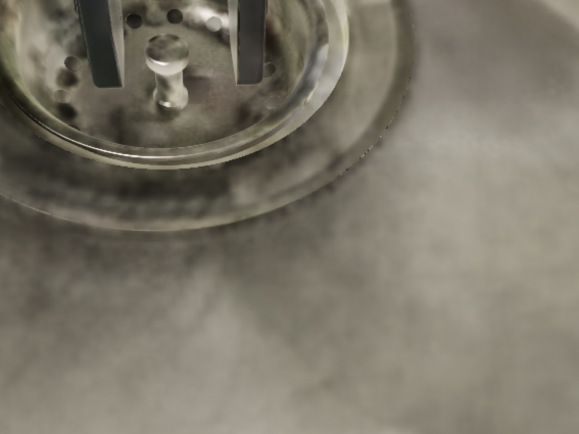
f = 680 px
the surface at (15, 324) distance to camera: 119 mm.
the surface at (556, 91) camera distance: 157 mm.
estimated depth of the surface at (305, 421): 115 mm.
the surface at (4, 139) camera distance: 140 mm.
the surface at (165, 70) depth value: 168 mm.
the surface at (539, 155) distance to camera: 147 mm.
